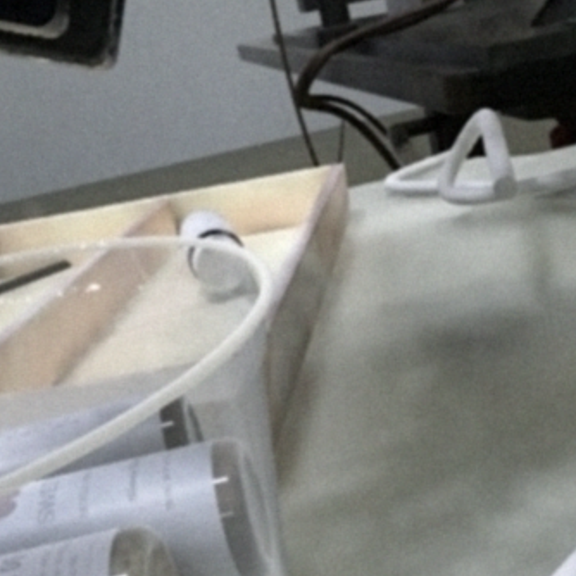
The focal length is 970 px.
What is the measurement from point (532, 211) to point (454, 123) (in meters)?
0.309

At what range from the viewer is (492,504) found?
20.6 cm

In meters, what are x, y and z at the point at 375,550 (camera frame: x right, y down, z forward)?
(0.018, 0.055, 0.200)

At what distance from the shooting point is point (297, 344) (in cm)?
30.9

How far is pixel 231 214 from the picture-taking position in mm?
505

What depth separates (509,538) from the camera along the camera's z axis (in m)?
0.191

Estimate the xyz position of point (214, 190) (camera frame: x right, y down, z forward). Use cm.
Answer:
(-3.6, -4.8, 50.4)

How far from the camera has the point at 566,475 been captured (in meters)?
0.210

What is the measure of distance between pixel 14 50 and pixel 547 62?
1.706 ft

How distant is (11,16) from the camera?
13.4 centimetres

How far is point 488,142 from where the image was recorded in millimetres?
338

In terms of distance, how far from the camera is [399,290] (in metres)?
0.367

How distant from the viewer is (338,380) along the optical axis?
295mm

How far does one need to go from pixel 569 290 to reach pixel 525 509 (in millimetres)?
140

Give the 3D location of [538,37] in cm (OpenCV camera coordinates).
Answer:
(16.1, -16.1, 62.1)

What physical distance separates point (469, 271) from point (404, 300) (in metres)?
0.034
